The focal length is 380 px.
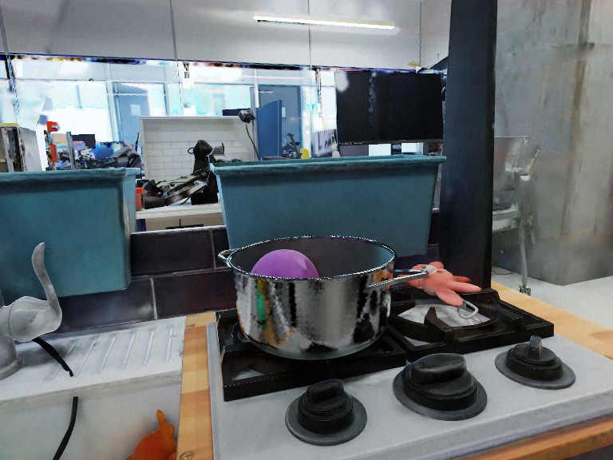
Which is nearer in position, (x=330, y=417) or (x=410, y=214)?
(x=330, y=417)

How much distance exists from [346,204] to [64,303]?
316 mm

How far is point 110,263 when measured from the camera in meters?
0.374

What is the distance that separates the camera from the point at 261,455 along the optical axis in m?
0.210

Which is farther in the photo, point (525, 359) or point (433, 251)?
point (433, 251)

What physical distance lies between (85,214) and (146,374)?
158 millimetres

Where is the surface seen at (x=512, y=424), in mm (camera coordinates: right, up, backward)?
(125, -118, -234)

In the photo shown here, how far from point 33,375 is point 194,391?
148 millimetres

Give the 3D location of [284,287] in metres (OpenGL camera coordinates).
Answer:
(-0.014, -0.036, -0.243)

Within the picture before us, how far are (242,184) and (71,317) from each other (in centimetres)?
22.9

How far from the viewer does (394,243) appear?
45.9cm

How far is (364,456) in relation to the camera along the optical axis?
20.8 cm

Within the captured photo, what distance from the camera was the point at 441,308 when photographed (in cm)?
38.1

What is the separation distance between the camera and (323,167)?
40.3 centimetres

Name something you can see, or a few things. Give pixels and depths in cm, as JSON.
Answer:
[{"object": "tap lever", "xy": [40, 270], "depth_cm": 32.7}, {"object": "stove knob", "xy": [324, 415], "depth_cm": 22.4}, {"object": "silver pot", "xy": [353, 319], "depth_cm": 25.3}, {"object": "pink plush rabbit", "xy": [444, 285], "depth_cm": 35.5}]

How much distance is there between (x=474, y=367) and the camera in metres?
0.287

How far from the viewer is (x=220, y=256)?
1.084ft

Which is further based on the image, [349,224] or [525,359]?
[349,224]
